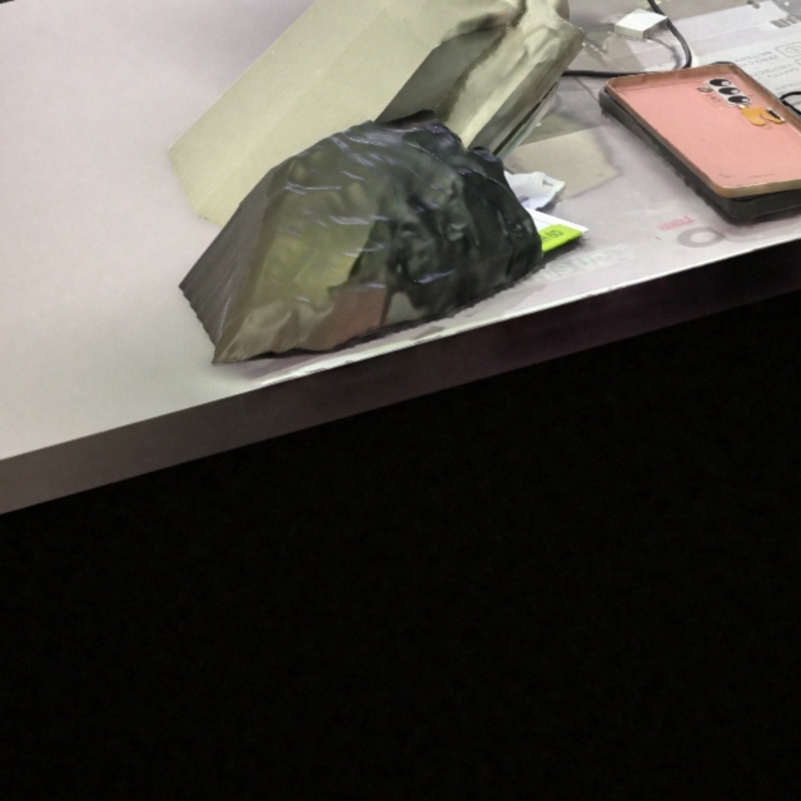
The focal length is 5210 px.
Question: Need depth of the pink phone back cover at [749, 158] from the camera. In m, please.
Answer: Roughly 2.76 m

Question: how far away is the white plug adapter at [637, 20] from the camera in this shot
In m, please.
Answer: Roughly 2.95 m

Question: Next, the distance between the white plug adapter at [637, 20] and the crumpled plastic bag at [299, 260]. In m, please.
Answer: Roughly 0.39 m

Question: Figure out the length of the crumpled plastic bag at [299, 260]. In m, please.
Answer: Roughly 0.18 m

